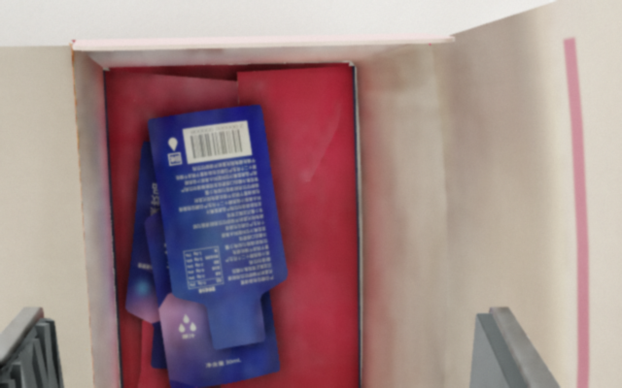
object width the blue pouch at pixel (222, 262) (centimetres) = 6.4
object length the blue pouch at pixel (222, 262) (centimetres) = 13.4
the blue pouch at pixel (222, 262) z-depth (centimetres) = 39.5
